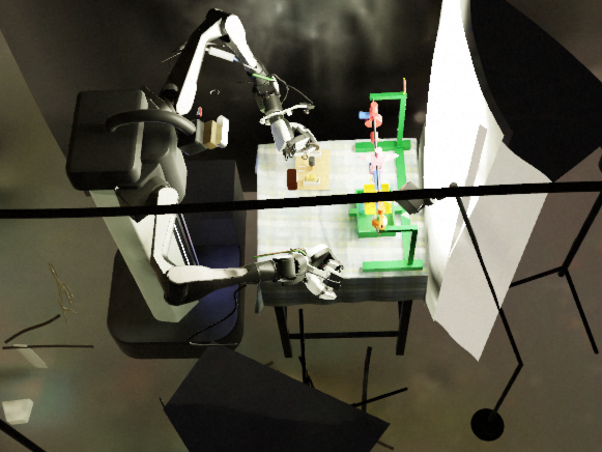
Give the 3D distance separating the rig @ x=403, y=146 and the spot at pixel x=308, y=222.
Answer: Best guess: 0.41 meters.
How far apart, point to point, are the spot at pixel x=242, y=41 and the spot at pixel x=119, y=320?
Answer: 1.21 meters or so.
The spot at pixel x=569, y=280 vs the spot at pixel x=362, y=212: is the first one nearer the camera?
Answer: no
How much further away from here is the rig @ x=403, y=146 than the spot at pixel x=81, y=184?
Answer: Approximately 0.48 meters.
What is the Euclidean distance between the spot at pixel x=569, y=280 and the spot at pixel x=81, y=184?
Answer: It comes to 1.82 meters.
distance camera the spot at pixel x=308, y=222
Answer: It's 2.58 meters away.
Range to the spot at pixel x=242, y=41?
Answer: Maybe 2.43 meters.
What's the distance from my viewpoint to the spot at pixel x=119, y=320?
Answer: 3.05 meters from the camera.
